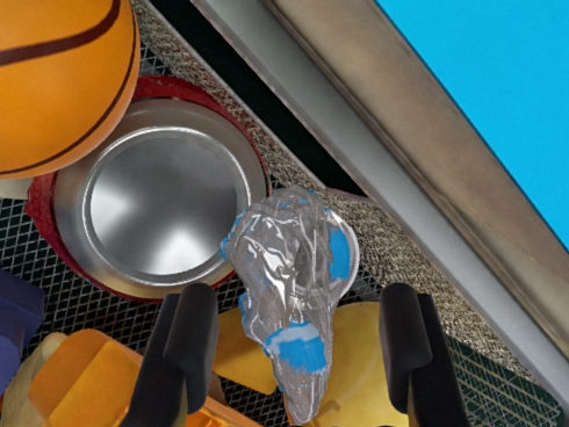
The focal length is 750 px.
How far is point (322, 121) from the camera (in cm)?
17.3
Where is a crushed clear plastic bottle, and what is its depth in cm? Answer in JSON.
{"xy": [294, 299], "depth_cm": 18.1}
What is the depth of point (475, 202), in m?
0.15
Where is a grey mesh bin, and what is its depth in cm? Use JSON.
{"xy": [286, 71], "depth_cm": 16.6}
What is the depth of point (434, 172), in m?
0.17
